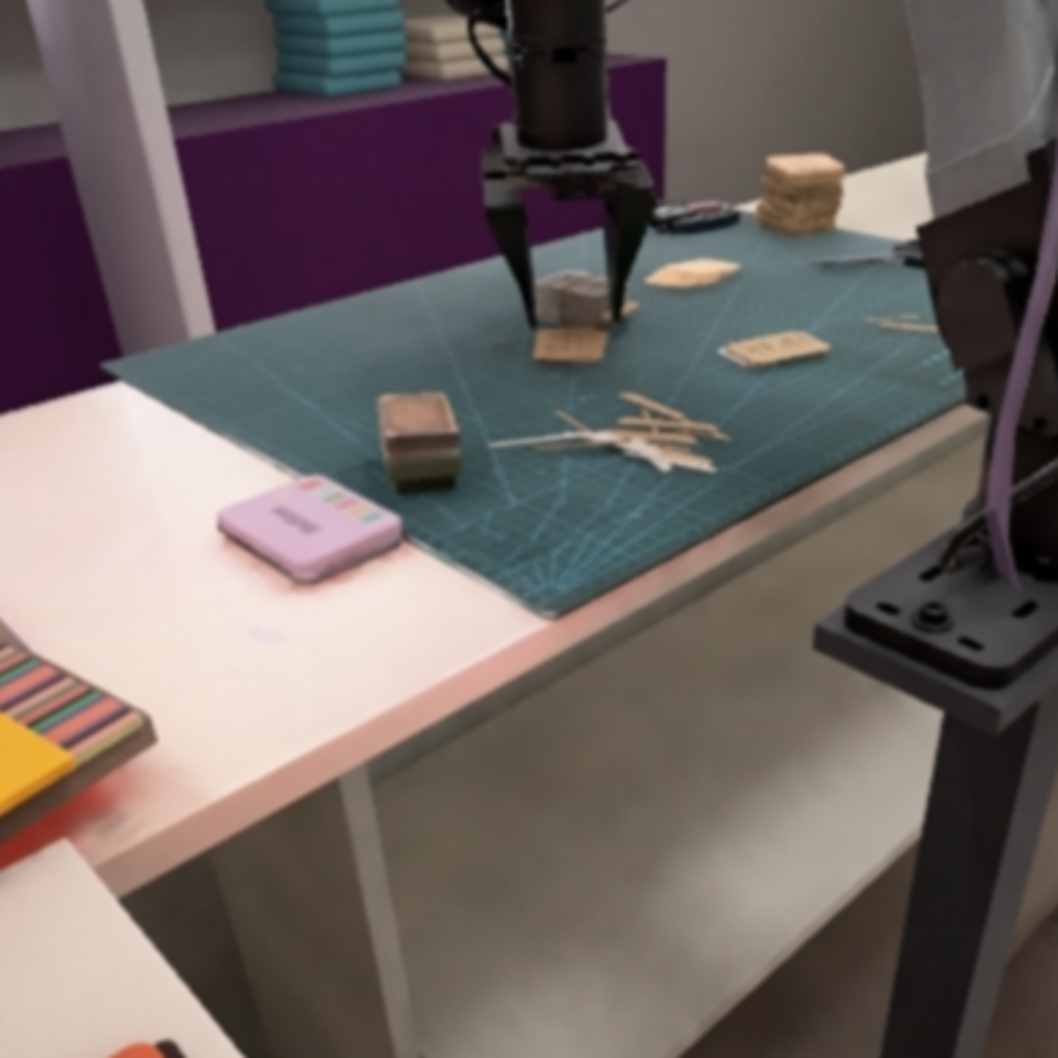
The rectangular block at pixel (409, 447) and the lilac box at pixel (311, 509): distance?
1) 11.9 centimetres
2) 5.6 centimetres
2
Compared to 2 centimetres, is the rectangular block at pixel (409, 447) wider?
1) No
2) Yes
2
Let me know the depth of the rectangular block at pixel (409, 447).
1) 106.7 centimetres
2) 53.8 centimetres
2
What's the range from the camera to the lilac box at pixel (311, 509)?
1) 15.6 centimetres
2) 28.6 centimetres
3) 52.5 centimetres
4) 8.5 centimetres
3
